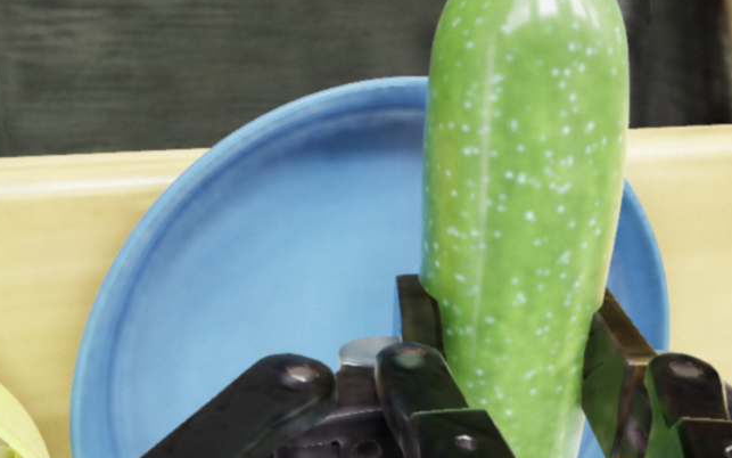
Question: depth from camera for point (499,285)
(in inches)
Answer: 5.6 inches from the camera.

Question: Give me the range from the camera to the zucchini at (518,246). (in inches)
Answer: 5.4 inches or so.

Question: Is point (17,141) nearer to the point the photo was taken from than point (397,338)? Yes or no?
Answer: no

